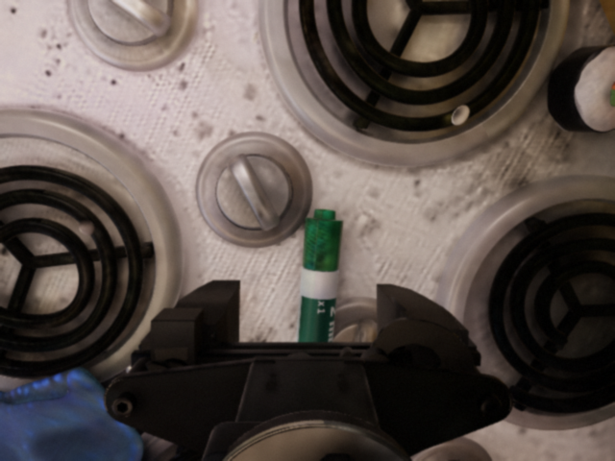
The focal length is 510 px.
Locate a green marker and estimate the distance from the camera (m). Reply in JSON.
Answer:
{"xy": [316, 329], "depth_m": 0.232}

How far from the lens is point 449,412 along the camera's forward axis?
5.01 inches

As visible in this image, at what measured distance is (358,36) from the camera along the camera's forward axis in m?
0.213

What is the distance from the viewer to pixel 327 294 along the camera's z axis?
0.231 metres

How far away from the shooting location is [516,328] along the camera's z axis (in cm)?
24.6

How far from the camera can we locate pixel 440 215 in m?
0.249

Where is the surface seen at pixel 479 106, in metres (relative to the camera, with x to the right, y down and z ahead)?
(0.075, -0.054, 0.221)

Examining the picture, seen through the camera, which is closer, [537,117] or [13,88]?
[13,88]

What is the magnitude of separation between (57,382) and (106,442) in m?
0.039

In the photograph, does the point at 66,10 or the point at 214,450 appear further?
the point at 66,10

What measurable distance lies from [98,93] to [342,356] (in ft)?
0.551

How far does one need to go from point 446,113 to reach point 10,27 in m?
0.190

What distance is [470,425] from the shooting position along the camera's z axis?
5.03 inches

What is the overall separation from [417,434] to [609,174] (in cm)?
19.0

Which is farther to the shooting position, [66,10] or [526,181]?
[526,181]

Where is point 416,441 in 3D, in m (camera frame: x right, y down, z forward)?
(0.027, 0.053, 0.128)

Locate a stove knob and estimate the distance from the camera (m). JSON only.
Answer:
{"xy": [259, 189], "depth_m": 0.221}

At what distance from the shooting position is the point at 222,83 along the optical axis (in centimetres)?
22.9

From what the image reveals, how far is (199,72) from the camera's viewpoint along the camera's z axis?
22.7cm
